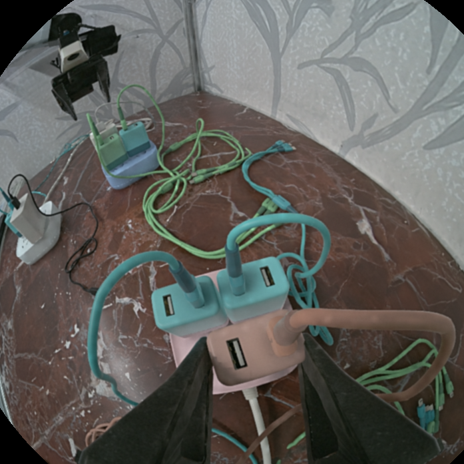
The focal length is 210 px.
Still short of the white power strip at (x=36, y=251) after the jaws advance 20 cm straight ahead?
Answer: nope
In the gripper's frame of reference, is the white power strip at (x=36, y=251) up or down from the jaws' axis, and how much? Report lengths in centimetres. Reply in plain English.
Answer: It's 1.1 cm down.
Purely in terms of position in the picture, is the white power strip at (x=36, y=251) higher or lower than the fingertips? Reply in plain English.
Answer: In the picture, the white power strip at (x=36, y=251) appears higher than the fingertips.
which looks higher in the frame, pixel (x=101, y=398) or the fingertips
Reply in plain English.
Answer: In the frame, the fingertips appear higher than pixel (x=101, y=398).
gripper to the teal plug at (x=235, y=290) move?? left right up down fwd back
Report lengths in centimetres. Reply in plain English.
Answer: 0.9 cm left, 2.0 cm up and 2.1 cm forward.
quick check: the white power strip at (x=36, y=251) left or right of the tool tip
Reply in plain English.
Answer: Pretty sure it's left.
